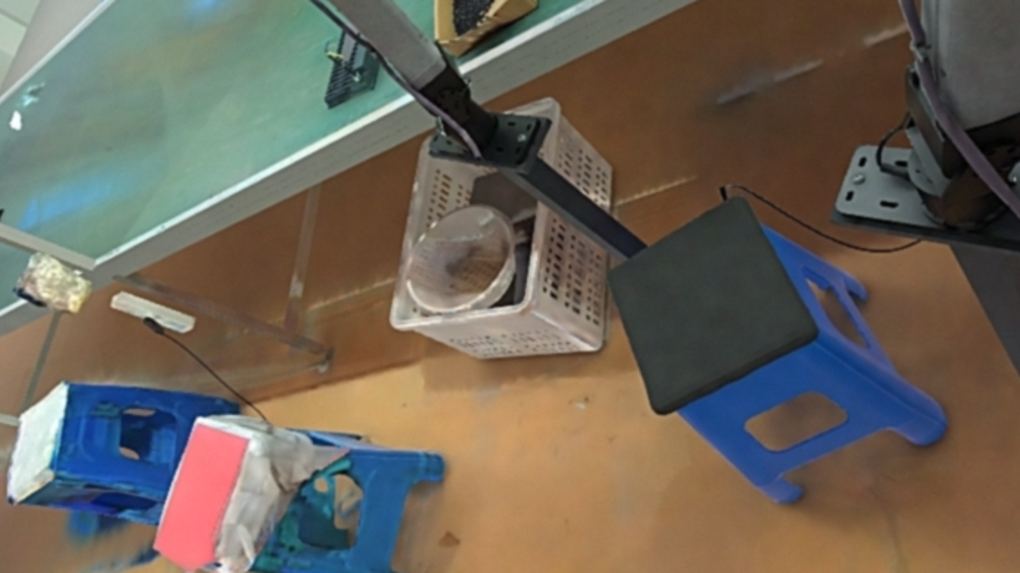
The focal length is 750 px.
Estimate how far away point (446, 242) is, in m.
1.787
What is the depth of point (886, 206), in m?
0.670
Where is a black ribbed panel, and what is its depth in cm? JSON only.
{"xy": [356, 80], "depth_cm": 133.6}
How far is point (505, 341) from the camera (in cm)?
175.8
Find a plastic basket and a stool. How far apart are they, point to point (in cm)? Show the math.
Plastic basket: pixel (535, 321), depth ≈ 158.9 cm
Stool: pixel (244, 468), depth ≈ 152.2 cm
Difference across the image ≈ 66.3 cm
Depth difference = 158.9 − 152.2 = 6.7 cm
Straight-line distance = √(difference across the image² + depth difference²) = √(66.3² + 6.7²) = 66.6 cm
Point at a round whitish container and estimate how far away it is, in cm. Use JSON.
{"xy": [480, 248], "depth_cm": 178.7}
